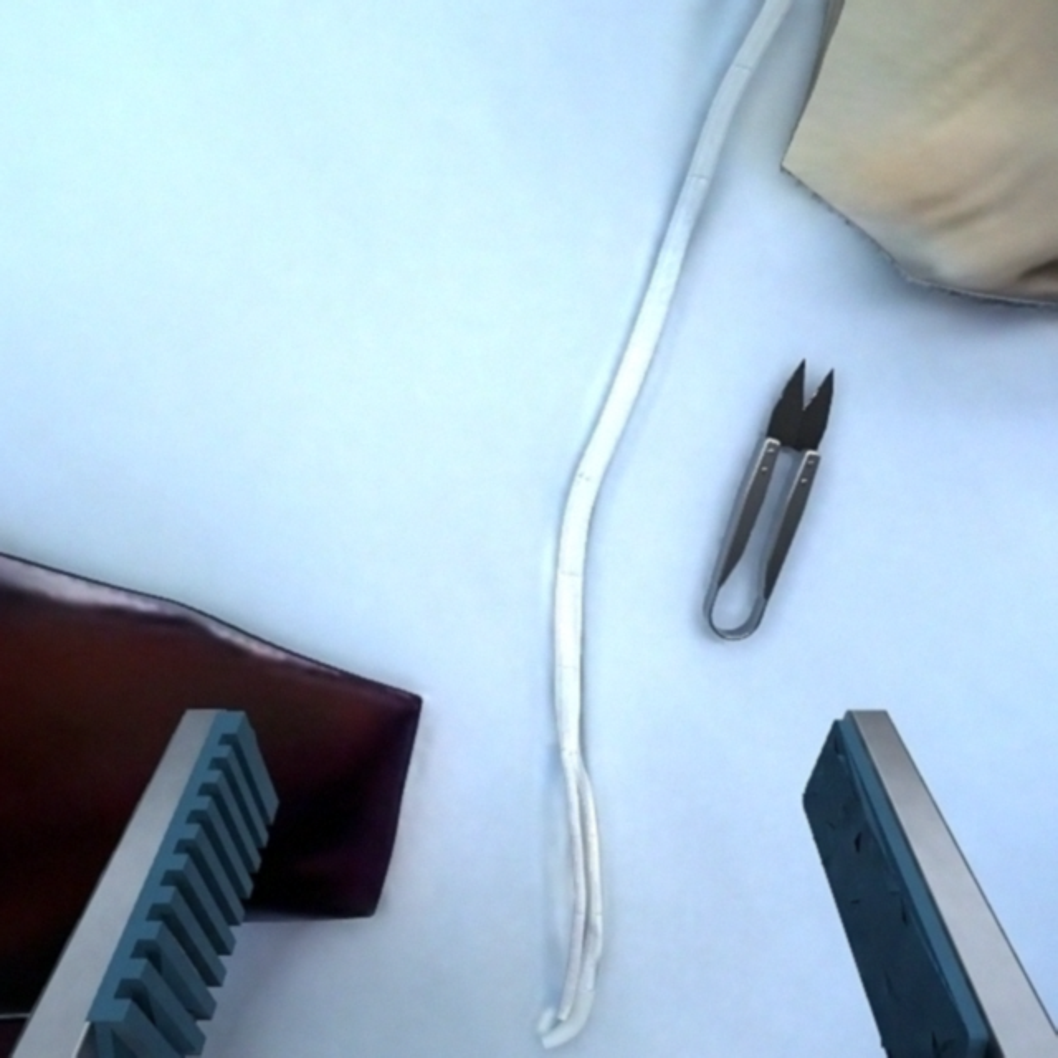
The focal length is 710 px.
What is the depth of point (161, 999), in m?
0.082
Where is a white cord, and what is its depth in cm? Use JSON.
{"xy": [566, 617], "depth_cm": 27.0}
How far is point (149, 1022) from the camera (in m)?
0.080
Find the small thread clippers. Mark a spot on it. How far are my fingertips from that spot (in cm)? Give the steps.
Where the fingertips would meet: pixel (535, 760), depth ≈ 11.3 cm
Small thread clippers: pixel (791, 409), depth ≈ 25.7 cm
Ahead = object depth − fingertip depth = 25.7 − 11.3 = 14.4 cm
Right of the fingertips ≈ 9.3 cm
Down from the fingertips ≈ -8.0 cm
Total distance = √(ahead² + right² + down²) = √(14.4² + 9.3² + (-8.0)²) = 18.9 cm
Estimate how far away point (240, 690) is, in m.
0.271
